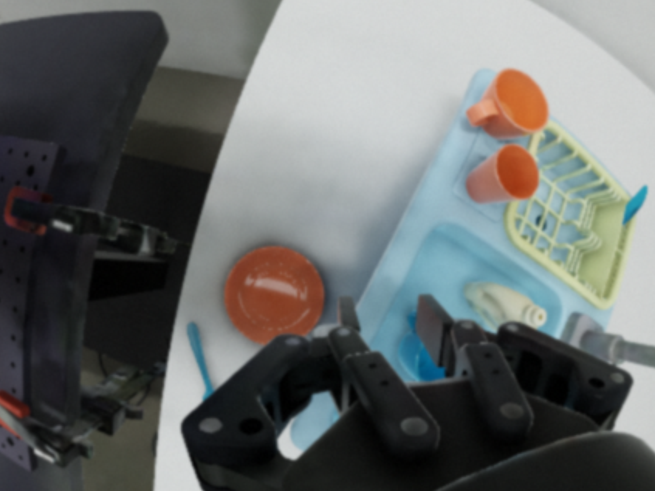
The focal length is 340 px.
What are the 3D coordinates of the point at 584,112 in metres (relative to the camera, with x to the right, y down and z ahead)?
(0.408, -0.211, 0.402)

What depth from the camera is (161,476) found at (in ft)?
1.02

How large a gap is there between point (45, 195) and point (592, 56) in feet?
2.60

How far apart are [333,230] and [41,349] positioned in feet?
1.00

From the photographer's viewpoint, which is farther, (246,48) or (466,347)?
(246,48)

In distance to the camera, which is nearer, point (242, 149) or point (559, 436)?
point (559, 436)

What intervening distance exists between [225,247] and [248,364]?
9.98 inches

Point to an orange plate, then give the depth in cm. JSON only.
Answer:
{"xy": [253, 290], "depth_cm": 33.3}

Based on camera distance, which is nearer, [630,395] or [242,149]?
[242,149]

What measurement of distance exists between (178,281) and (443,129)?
676mm

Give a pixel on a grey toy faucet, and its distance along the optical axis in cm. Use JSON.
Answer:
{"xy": [612, 349], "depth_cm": 21.1}

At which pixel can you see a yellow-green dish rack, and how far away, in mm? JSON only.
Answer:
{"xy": [601, 267], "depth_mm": 281}

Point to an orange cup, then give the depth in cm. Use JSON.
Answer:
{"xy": [524, 115], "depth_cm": 25.3}

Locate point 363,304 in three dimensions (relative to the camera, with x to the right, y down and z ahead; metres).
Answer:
(0.027, 0.044, 0.250)

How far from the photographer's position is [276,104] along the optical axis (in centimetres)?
35.0

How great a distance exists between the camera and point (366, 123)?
1.180 feet

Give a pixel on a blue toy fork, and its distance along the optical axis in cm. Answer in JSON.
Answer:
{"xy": [195, 346], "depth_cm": 32.2}

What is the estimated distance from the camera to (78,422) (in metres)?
0.22

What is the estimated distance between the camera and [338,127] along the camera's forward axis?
0.36m

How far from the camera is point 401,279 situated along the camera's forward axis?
25.2 cm

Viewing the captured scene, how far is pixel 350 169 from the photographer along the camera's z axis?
0.35 metres

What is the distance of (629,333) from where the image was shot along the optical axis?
390 mm
